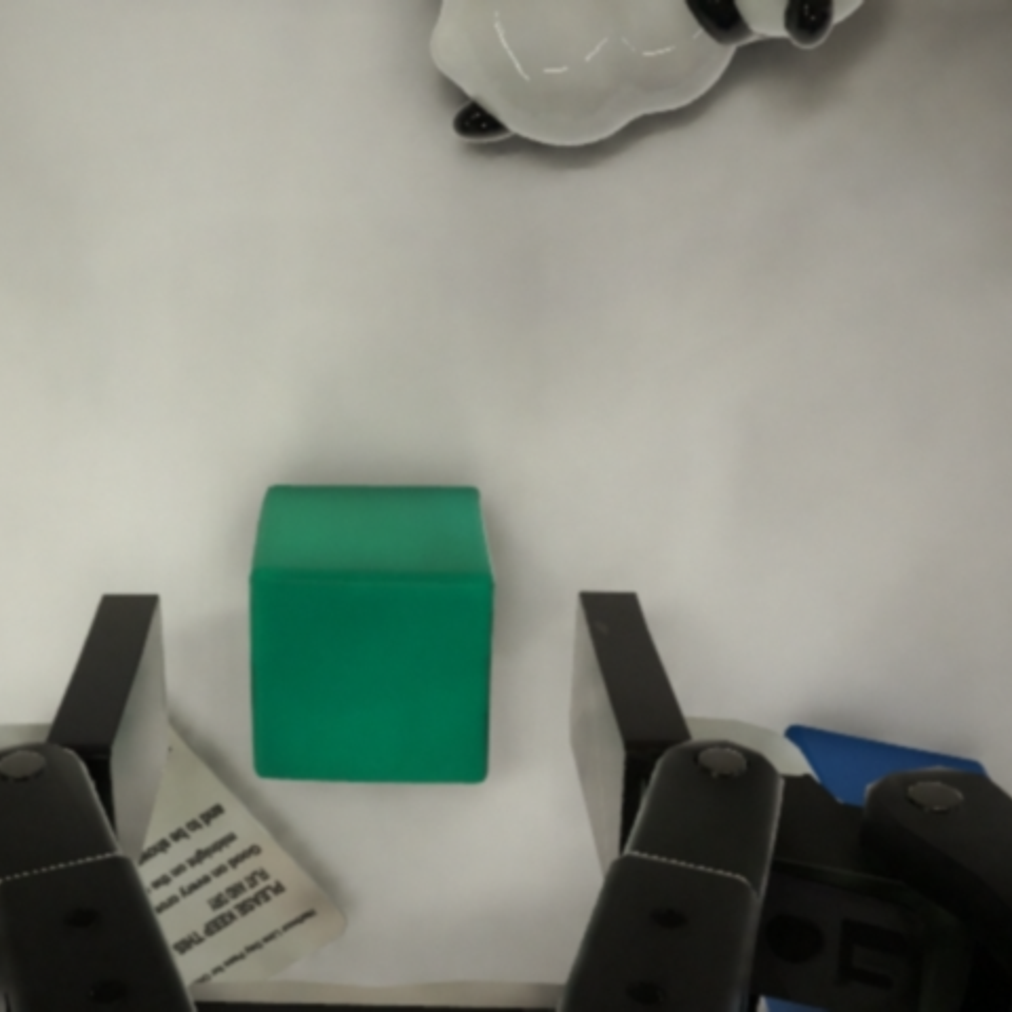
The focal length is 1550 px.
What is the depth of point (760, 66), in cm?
18.8
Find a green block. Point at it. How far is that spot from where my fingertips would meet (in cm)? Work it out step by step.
Where the fingertips would meet: pixel (370, 658), depth ≈ 19.4 cm
Green block: pixel (399, 641), depth ≈ 18.4 cm
Ahead = object depth - fingertip depth = 18.4 - 19.4 = -1.0 cm
Right of the fingertips ≈ 0.3 cm
Down from the fingertips ≈ -0.3 cm
Straight-line distance = √(ahead² + right² + down²) = √((-1.0)² + 0.3² + (-0.3)²) = 1.1 cm
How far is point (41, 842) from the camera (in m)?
0.13
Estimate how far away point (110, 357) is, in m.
0.20
